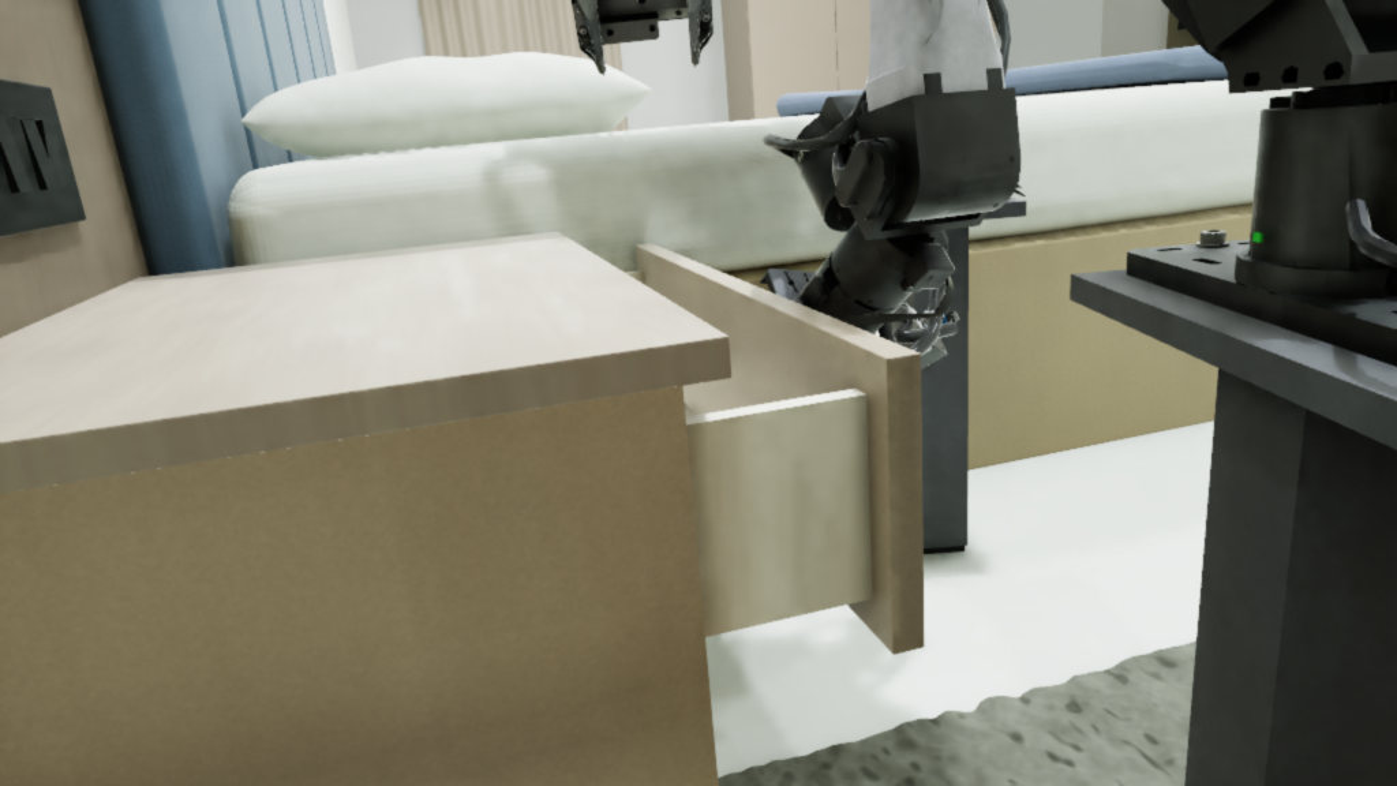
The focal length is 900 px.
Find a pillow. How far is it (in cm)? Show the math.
Pixel: (491, 104)
Endpoints: (242, 118), (642, 83)
Span in pixels = sqrt((642 - 242)**2 + (118 - 83)**2) = 402 px
Actual span ~ 42.7 cm
Distance = focal length * actual span / span in pixels = 900 * 42.7 / 402 = 95.6 cm
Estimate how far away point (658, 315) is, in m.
0.44
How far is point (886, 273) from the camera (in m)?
0.55
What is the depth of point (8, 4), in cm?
62.2
